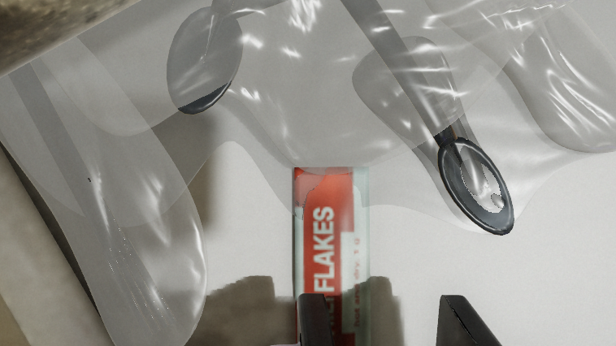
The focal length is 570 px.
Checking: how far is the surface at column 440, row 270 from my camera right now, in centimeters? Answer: 19.6cm
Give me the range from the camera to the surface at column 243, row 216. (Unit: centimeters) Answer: 19.3cm
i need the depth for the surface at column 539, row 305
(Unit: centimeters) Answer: 19.7cm
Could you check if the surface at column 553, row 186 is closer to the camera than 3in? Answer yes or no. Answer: no
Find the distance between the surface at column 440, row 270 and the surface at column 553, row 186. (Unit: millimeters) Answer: 49mm
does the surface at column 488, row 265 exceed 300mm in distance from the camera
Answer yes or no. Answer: no
